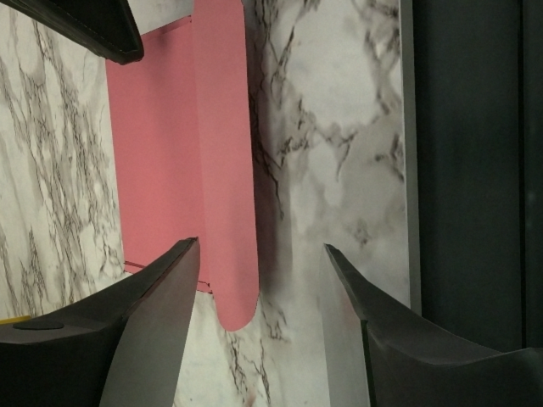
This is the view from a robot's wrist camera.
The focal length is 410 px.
The camera sees pixel (44, 200) at a depth of 369 mm.
The z-distance from the camera to pixel (287, 286) is 196 mm.
The camera's distance to pixel (63, 302) is greater than its distance to pixel (225, 288) by 185 mm.
Seen from the camera, pixel (260, 125) lies at a depth of 194 mm.
distance from pixel (63, 302) to pixel (306, 170) is roughly 299 mm
